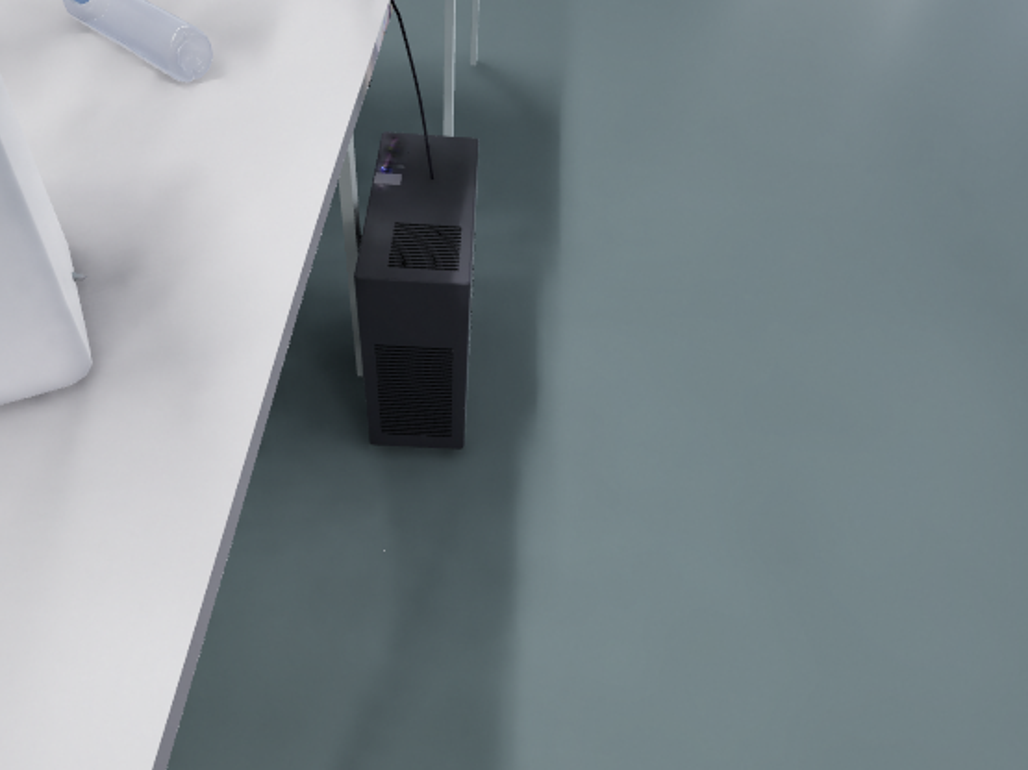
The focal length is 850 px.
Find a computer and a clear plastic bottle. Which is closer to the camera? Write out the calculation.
Computer: at (408, 215), depth ≈ 141.3 cm
Clear plastic bottle: at (191, 58), depth ≈ 99.5 cm
Depths: 99.5 < 141.3
Answer: clear plastic bottle
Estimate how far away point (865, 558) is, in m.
1.547
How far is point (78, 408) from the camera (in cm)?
67.4
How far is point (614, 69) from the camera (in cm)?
267.7
